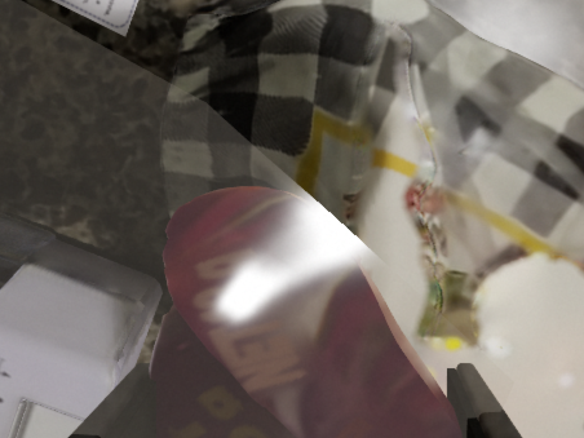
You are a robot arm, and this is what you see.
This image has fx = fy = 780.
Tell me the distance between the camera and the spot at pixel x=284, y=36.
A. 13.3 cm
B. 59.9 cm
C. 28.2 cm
C
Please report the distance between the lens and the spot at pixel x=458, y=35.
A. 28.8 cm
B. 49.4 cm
A
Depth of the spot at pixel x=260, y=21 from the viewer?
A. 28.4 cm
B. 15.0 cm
A
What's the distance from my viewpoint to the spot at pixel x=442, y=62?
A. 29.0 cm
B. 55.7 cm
A
